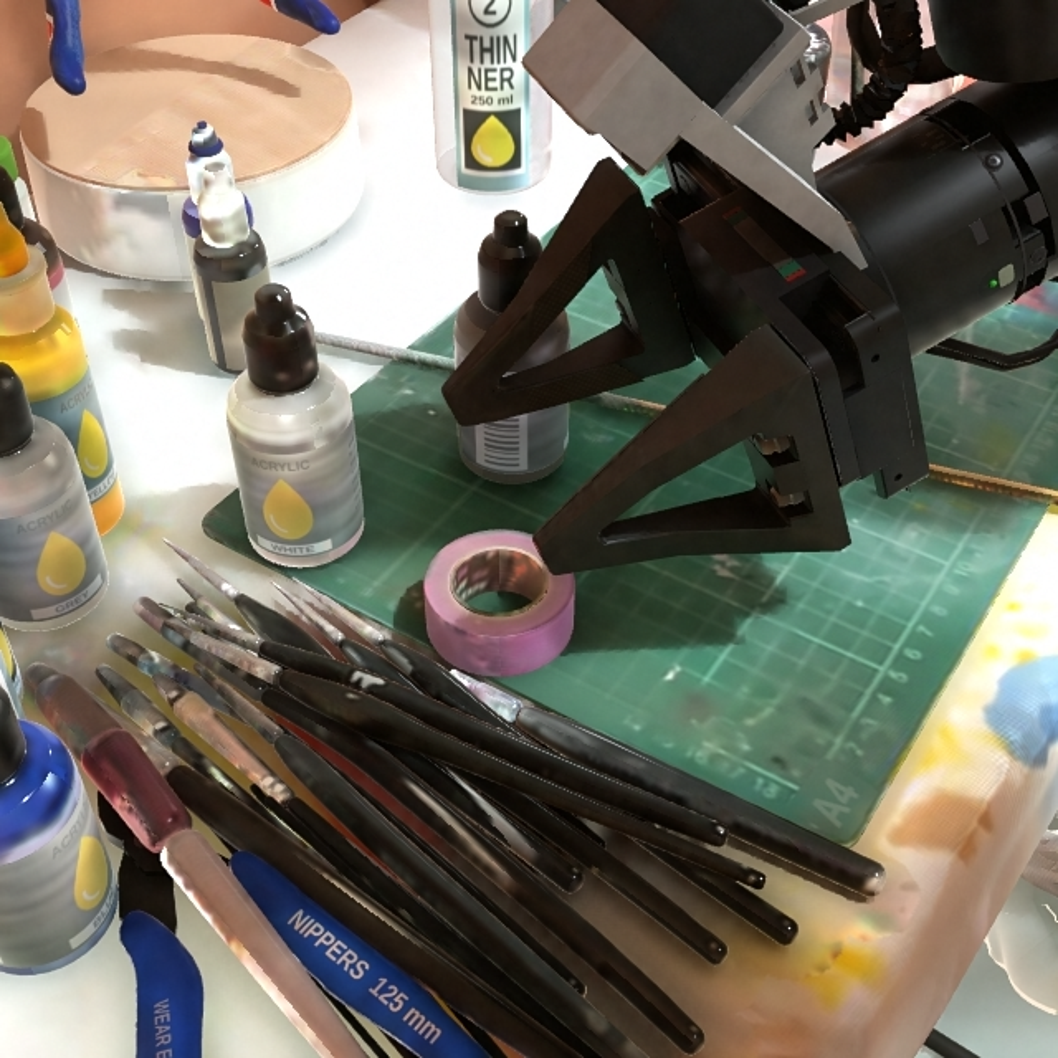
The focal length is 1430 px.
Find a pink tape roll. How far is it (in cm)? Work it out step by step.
Pixel: (524, 572)
Endpoints: (425, 602), (573, 602)
Size in the image = 573 - 425 = 148 px
Actual size ≈ 4.1 cm
Distance = focal length * actual size / size in the image = 1430 * 4.1 / 148 = 39.6 cm
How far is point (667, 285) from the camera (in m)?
0.411
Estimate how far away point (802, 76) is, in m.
0.337
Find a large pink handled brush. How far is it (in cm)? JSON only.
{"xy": [113, 754], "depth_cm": 35.8}
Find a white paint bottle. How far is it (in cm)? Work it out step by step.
Pixel: (276, 495)
Endpoints: (236, 474), (358, 457)
Size in the image = sqrt((358 - 236)^2 + (474 - 457)^2) = 123 px
Actual size ≈ 3.5 cm
Distance = focal length * actual size / size in the image = 1430 * 3.5 / 123 = 40.7 cm
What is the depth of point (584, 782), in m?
0.361
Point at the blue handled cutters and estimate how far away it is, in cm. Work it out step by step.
Pixel: (422, 1034)
Endpoints: (326, 989), (365, 942)
Size in the image = sqrt((365 - 326)^2 + (989 - 942)^2) = 61 px
Actual size ≈ 1.3 cm
Distance = focal length * actual size / size in the image = 1430 * 1.3 / 61 = 30.5 cm
